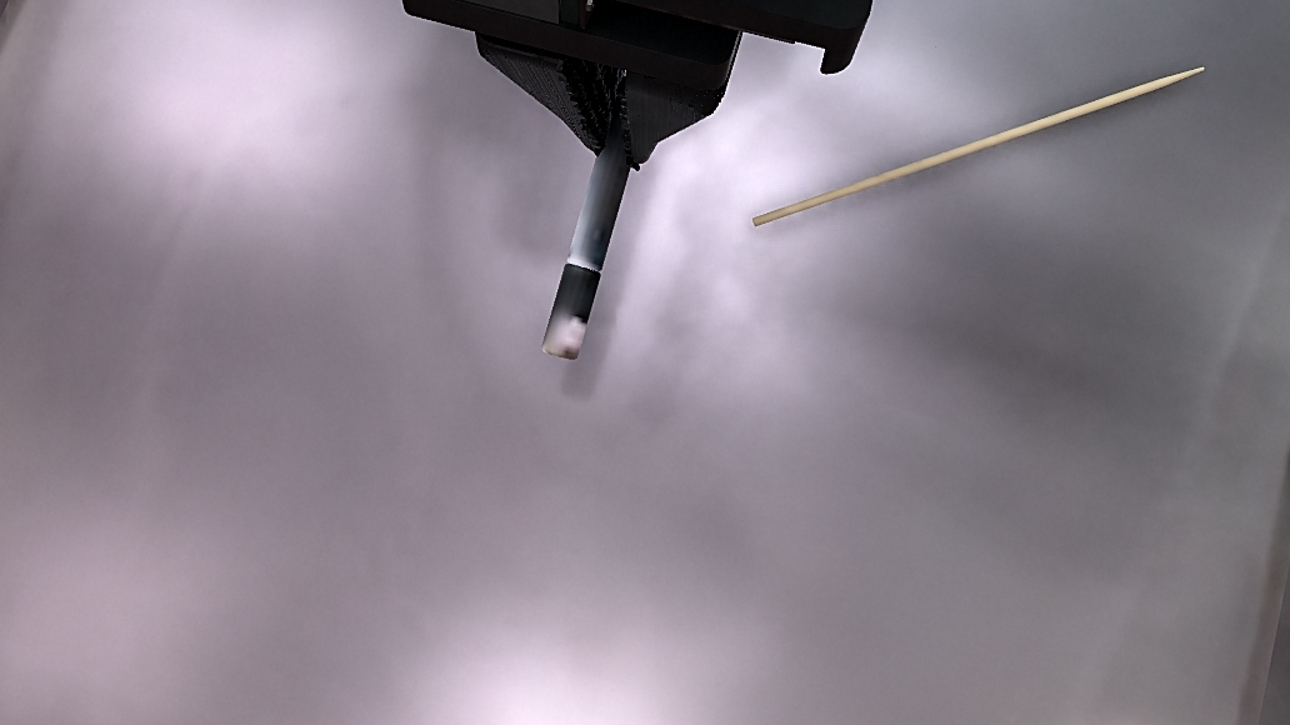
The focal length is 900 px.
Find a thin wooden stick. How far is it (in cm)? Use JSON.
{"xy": [1018, 130], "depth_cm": 28.6}
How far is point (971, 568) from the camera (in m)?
0.267
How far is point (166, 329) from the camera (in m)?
0.307
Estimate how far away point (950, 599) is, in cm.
26.6
